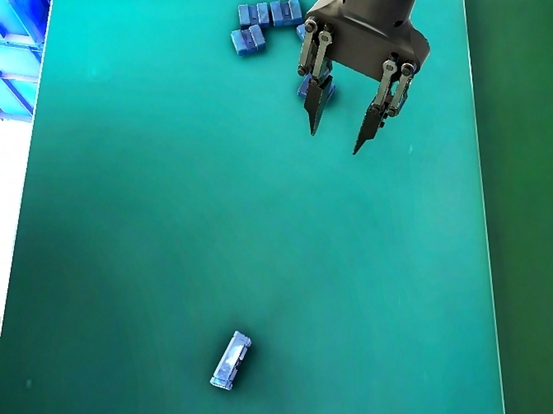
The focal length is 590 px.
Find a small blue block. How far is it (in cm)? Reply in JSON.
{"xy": [285, 16], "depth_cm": 59.5}
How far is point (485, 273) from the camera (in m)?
0.529
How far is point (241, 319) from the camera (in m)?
0.508
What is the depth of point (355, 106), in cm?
57.5
